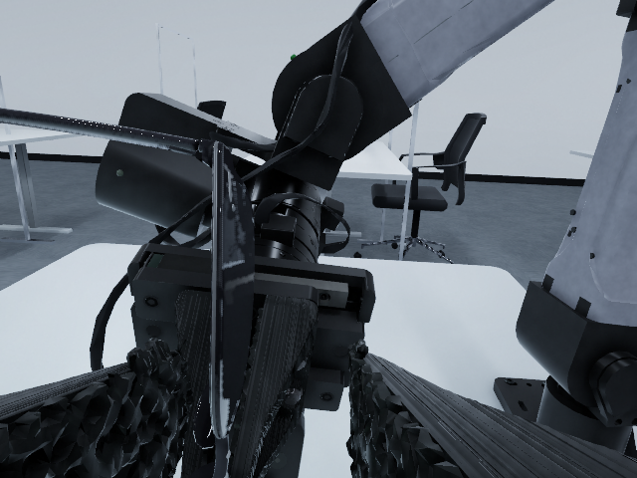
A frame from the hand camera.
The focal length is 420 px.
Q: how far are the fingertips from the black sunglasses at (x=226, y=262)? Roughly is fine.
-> 1 inch
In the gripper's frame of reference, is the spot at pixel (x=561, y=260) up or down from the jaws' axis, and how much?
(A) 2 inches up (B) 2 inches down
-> (B)
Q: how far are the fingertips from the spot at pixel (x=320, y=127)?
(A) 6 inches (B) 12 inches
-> (A)
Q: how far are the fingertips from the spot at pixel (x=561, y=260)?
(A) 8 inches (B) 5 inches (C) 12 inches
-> (C)
